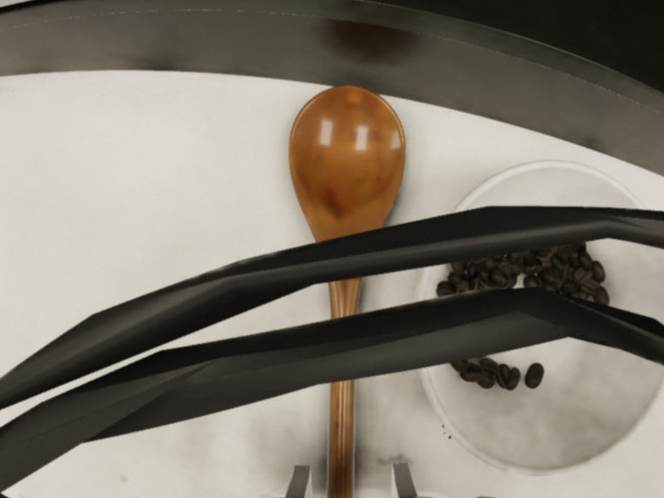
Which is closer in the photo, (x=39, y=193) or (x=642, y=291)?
(x=642, y=291)

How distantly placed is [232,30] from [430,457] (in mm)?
205

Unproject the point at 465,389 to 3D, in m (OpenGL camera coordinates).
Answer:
(0.057, -0.060, -0.166)

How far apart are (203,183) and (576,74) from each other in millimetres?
162

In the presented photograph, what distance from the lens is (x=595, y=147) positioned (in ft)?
0.595

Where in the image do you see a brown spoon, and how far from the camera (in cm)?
(356, 148), 18.0 cm

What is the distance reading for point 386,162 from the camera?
177 mm

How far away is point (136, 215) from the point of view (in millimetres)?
187

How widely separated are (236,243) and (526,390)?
0.149m

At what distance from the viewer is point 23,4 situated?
11.8cm

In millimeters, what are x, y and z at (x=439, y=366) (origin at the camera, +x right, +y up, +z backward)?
(44, -48, -162)

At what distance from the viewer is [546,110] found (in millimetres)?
163

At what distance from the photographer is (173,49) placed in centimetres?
17.1

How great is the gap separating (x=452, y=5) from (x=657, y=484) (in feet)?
0.881

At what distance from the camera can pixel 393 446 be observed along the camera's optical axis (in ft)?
0.568

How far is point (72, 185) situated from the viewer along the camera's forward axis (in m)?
0.190

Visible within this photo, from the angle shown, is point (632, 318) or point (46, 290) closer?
point (632, 318)

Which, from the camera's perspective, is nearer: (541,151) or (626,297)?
(626,297)
